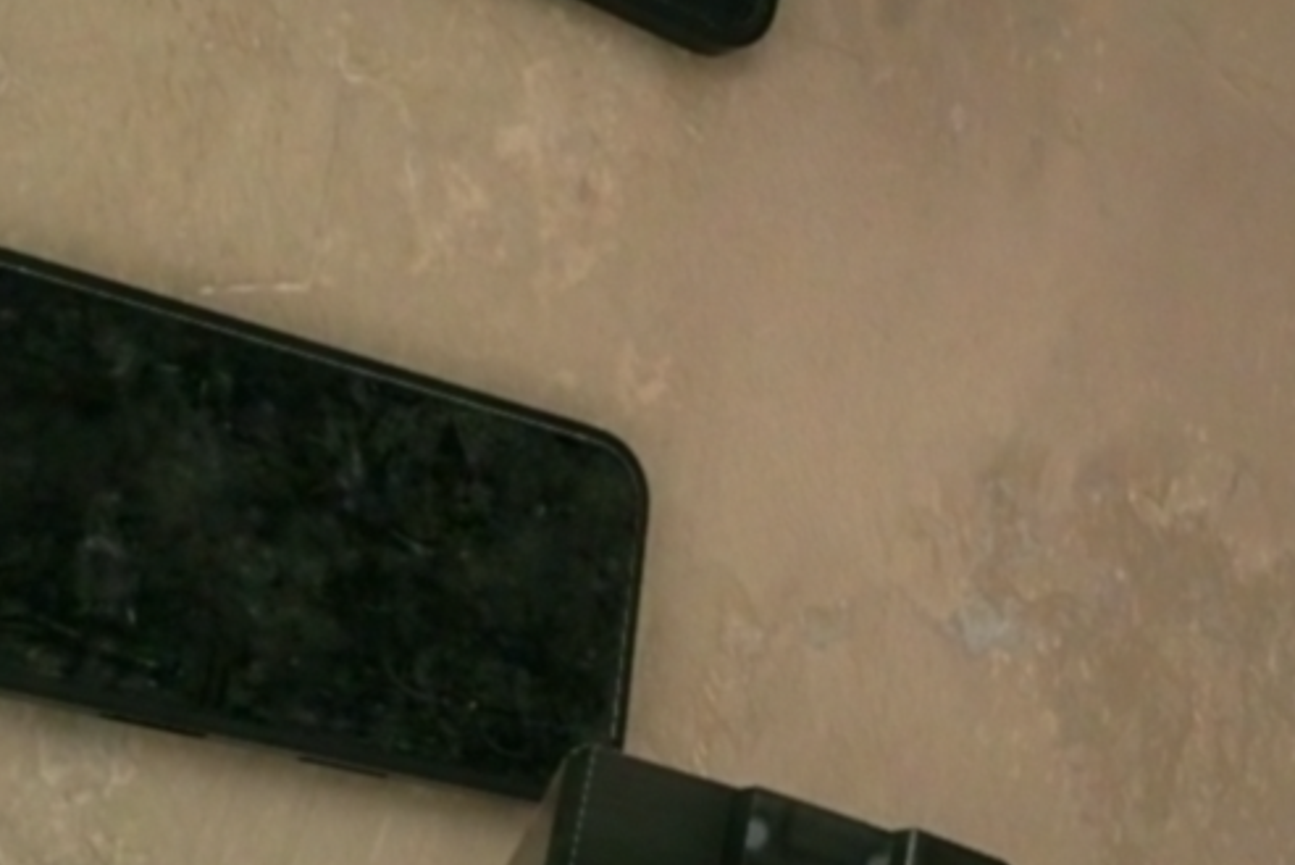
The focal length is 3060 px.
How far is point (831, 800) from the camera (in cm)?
64.3
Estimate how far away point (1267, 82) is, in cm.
77.3
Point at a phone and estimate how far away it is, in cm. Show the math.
Position in the image: (156, 561)
Edge pixels: (229, 719), (308, 355)
Span in the image = sqrt((308 - 229)^2 + (719 - 355)^2) = 372 px
Physical span ≈ 7.0 cm
Distance from the camera = focal length * physical span / span in the image = 3060 * 7.0 / 372 = 57.6 cm
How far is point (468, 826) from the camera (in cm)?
58.5
